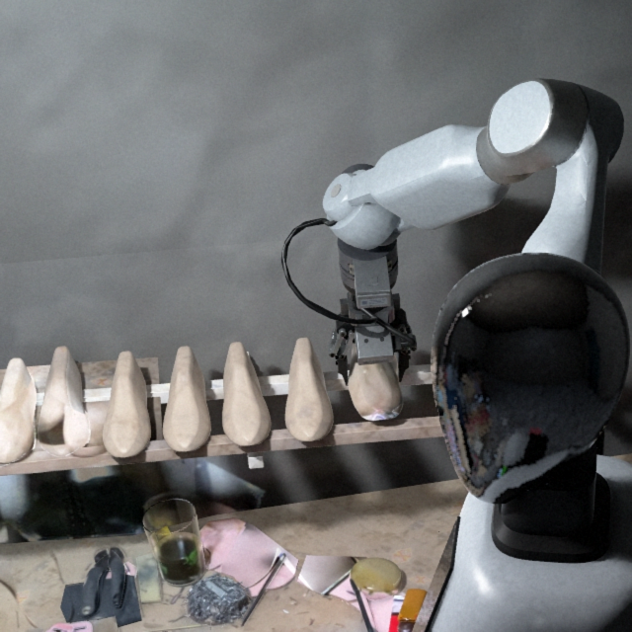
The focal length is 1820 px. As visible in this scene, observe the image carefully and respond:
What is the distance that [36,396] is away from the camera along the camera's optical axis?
251.1 centimetres

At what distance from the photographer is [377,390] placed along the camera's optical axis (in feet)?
7.855

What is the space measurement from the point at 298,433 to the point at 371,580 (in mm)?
260

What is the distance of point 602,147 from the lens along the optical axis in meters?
1.931

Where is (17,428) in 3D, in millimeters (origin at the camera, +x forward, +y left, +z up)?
(2413, 397, -149)

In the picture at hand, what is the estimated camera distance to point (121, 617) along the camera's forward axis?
2.518m

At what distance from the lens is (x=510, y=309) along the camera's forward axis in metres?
1.531

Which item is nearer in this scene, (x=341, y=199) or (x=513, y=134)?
(x=513, y=134)

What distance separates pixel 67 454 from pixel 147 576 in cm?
28.5

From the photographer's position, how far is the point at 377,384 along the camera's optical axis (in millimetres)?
2400

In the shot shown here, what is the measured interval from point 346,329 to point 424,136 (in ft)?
1.148

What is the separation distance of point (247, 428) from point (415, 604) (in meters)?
0.322

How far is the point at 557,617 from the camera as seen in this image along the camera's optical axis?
5.249 ft

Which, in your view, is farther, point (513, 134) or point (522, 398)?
point (513, 134)

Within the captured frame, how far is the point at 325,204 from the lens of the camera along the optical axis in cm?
223.2

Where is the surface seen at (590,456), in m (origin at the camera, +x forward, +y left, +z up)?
(1.661, -0.250, -0.129)

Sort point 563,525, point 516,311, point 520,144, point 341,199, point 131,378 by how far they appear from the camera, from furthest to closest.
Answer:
1. point 131,378
2. point 341,199
3. point 520,144
4. point 563,525
5. point 516,311
